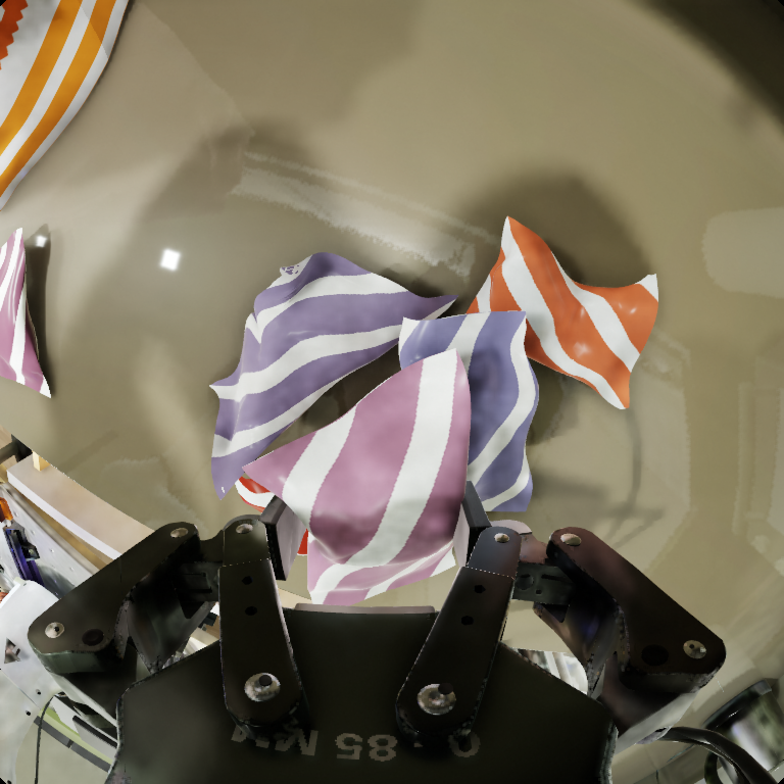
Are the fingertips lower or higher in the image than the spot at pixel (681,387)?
lower

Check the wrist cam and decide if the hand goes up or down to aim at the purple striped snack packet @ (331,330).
up

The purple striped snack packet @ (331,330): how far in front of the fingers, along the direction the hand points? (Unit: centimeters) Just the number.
1.5

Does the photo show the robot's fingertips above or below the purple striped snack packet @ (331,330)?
below

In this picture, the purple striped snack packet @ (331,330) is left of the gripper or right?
left

